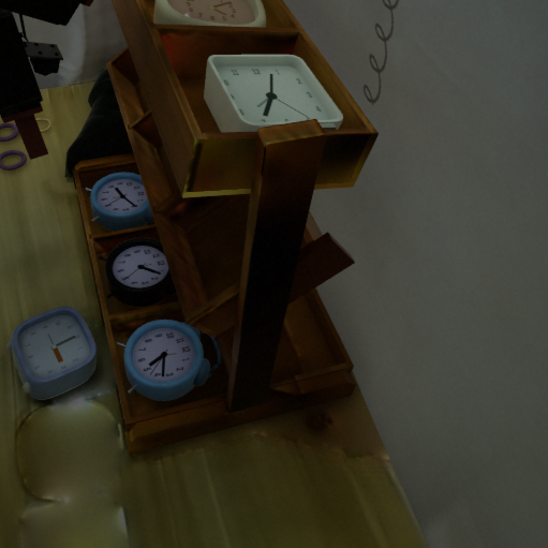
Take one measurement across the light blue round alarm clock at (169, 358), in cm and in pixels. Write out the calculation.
Actual size ≈ 11.0 cm
Endpoints: (125, 369), (218, 346)
Size in the image = √((218 − 125)² + (369 − 346)²) = 96 px
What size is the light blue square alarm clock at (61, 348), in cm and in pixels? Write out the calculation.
Actual size ≈ 8.9 cm
Endpoints: (16, 368), (92, 336)
Size in the image = √((92 − 16)² + (368 − 336)²) = 82 px
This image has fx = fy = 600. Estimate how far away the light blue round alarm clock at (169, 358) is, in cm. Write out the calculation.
Depth = focal length × actual size / size in the image = 600 × 11.0 / 96 = 68.8 cm
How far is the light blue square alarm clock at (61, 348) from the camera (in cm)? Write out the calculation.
Depth = focal length × actual size / size in the image = 600 × 8.9 / 82 = 65.1 cm
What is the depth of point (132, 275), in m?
0.745
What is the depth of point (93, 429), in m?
0.655
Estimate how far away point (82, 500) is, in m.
0.607
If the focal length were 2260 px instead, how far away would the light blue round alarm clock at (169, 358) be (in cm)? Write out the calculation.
Depth = focal length × actual size / size in the image = 2260 × 11.0 / 96 = 259.0 cm
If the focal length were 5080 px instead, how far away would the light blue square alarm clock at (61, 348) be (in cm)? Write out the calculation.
Depth = focal length × actual size / size in the image = 5080 × 8.9 / 82 = 551.4 cm
